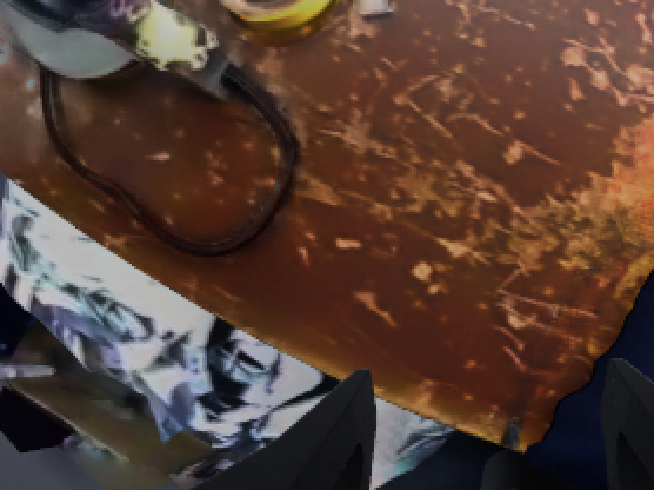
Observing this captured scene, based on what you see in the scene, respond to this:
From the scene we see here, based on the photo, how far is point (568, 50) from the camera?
28.9cm

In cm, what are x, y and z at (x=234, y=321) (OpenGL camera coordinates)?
(-5.8, -4.7, -34.9)

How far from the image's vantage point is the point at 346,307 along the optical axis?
327 millimetres

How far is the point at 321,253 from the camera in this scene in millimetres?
332

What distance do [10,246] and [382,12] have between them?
540 mm

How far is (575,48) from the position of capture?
11.34 inches

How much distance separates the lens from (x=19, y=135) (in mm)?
408

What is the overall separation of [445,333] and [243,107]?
0.599ft

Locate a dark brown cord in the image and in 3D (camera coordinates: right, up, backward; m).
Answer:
(259, 229), at (-0.040, 0.008, -0.335)

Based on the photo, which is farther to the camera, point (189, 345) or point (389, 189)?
point (189, 345)

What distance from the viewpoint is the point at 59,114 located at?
0.395m

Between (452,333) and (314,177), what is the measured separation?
11.9 cm

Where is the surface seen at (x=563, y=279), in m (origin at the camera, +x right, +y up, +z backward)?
(0.128, -0.021, -0.291)

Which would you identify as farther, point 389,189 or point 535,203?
point 389,189

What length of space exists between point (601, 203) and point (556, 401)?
0.378ft

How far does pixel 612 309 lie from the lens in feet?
0.928

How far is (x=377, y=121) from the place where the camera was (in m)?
0.322

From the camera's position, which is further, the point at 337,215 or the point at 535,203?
the point at 337,215
